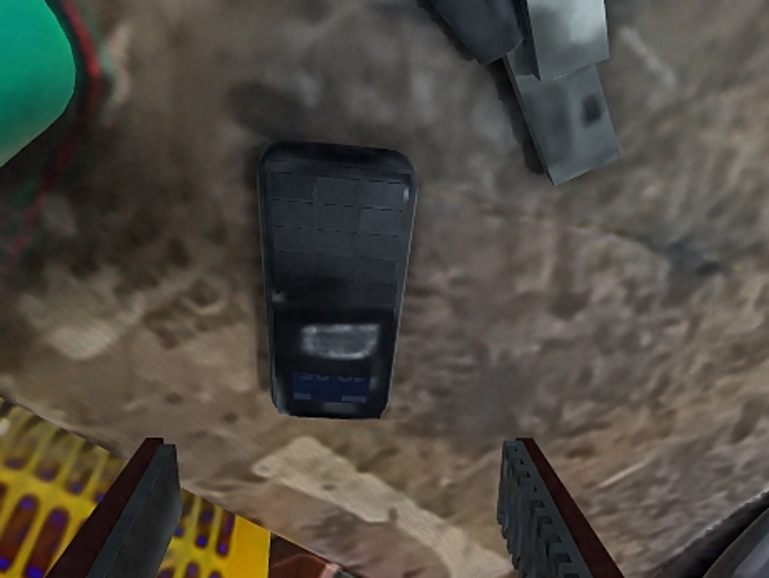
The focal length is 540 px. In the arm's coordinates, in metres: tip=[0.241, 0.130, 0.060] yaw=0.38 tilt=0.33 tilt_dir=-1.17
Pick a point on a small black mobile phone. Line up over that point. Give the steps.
Small black mobile phone: at (319, 228)
Going straight down, the gripper lands at: (342, 278)
Gap right in the picture ≈ -0.007 m
Gap up in the picture ≈ 0.019 m
Picture right, in the arm's axes = (cos(yaw), sin(yaw)) = (cos(0.38), sin(0.38)) = (0.929, 0.371)
Picture up, in the arm's axes = (-sin(yaw), cos(yaw)) = (-0.371, 0.929)
Move = gap right × picture right + gap up × picture up = -0.007 × (0.929, 0.371) + 0.019 × (-0.371, 0.929) = (-0.014, 0.015) m
New position = tip + move = (0.241, 0.130) + (-0.014, 0.015) = (0.227, 0.145) m
Distance to move = √((-0.014)² + 0.015²) = 0.021 m
Lined up already (within 0.02 m)? 0.021 ≥ 0.02, so no
